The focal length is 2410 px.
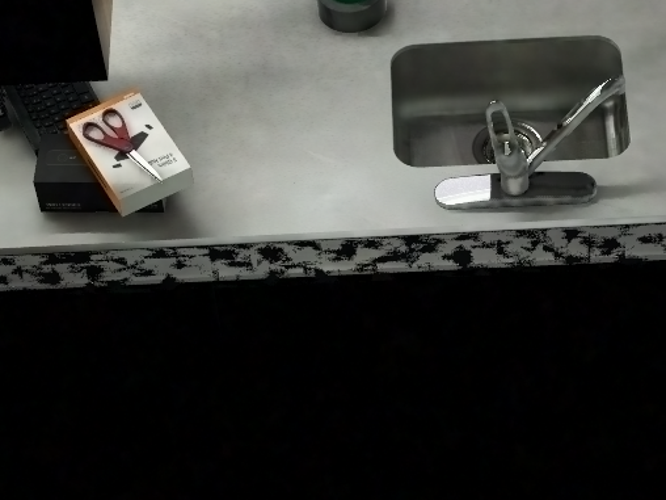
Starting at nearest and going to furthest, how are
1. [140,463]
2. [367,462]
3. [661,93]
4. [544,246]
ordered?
1. [544,246]
2. [661,93]
3. [140,463]
4. [367,462]

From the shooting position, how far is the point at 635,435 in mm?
4396

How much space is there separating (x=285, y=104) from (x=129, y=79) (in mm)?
270

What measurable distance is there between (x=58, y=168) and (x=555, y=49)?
0.864 meters

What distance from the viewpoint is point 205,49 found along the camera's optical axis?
4035 millimetres

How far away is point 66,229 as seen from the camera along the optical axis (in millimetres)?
3816

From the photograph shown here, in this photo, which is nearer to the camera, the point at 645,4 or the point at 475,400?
the point at 645,4

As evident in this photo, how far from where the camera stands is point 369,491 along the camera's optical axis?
177.22 inches

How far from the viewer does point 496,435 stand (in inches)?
172.88

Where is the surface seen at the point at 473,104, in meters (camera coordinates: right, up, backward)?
(0.241, 0.249, -4.116)

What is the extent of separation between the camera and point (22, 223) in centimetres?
382.8

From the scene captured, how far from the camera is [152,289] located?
3.793m

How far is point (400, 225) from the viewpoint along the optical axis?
377.8 cm

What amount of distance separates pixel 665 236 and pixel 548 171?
0.262 m

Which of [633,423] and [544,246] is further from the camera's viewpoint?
[633,423]

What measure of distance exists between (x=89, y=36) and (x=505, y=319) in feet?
3.703

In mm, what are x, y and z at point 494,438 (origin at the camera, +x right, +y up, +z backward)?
(297, -346, -4401)
